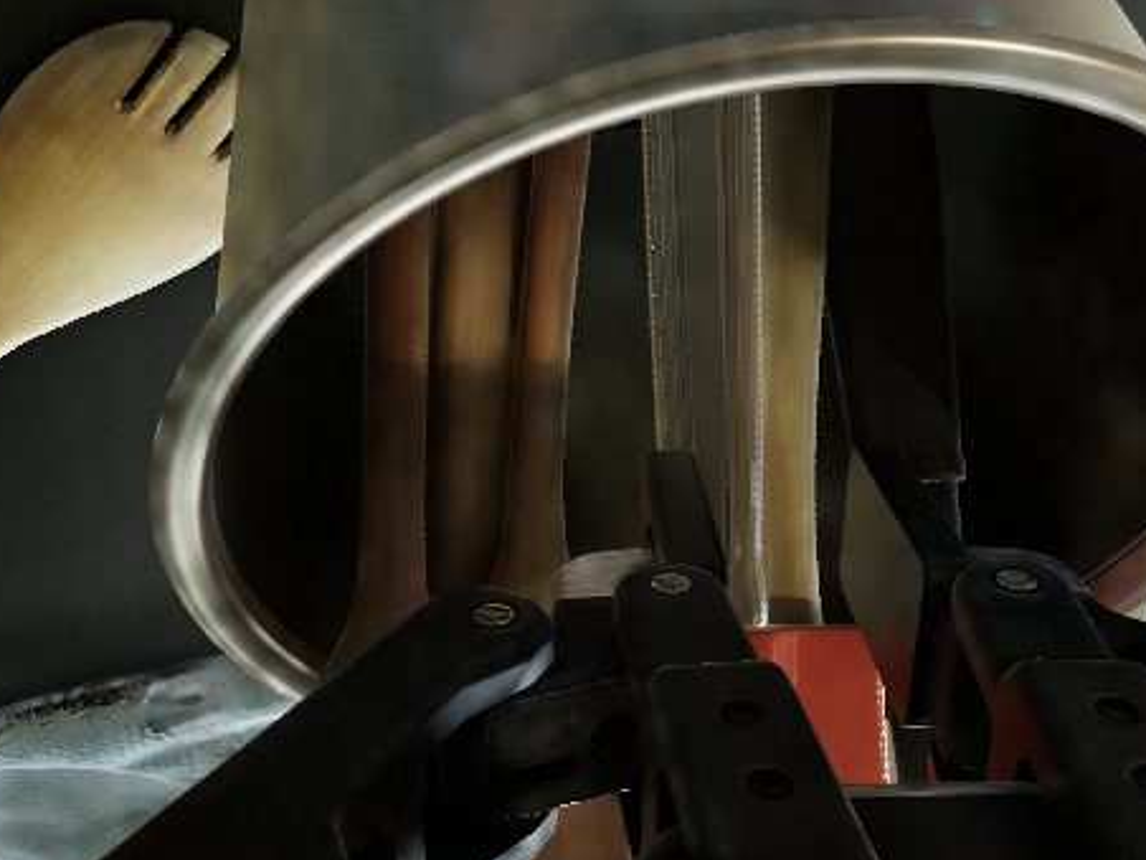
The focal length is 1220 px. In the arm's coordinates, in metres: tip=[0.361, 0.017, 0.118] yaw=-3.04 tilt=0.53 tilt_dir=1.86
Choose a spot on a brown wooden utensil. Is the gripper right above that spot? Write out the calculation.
Brown wooden utensil: at (548, 260)
Spot straight below the gripper: (714, 308)
Error right in the picture ≈ -0.026 m
Error up in the picture ≈ 0.010 m
Picture right, in the arm's axes = (cos(yaw), sin(yaw)) = (cos(-3.04), sin(-3.04)) = (-0.995, -0.101)
Picture up, in the arm's axes = (-sin(yaw), cos(yaw)) = (0.101, -0.995)
Move = error right * picture right + error up * picture up = -0.026 * (-0.995, -0.101) + 0.010 * (0.101, -0.995) = (0.027, -0.007) m
New position = tip + move = (0.361, 0.017) + (0.027, -0.007) = (0.388, 0.010) m
Distance to move = sqrt(0.027^2 + (-0.007)^2) = 0.028 m
Lined up (within 0.02 m)? 0.028 >= 0.02, so no
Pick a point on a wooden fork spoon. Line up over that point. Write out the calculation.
Wooden fork spoon: at (117, 219)
Spot straight below the gripper: (714, 308)
Error right in the picture ≈ -0.119 m
Error up in the picture ≈ -0.058 m, ignoring height (the point only appears above the landing spot because of the viewpoint)
Picture right, in the arm's axes = (cos(yaw), sin(yaw)) = (cos(-3.04), sin(-3.04)) = (-0.995, -0.101)
Picture up, in the arm's axes = (-sin(yaw), cos(yaw)) = (0.101, -0.995)
Move = error right * picture right + error up * picture up = -0.119 * (-0.995, -0.101) + (-0.058) * (0.101, -0.995) = (0.113, 0.070) m
New position = tip + move = (0.361, 0.017) + (0.113, 0.070) = (0.474, 0.087) m
Distance to move = sqrt(0.113^2 + 0.070^2) = 0.133 m
Lined up before the move (within 0.02 m)? 0.133 >= 0.02, so no
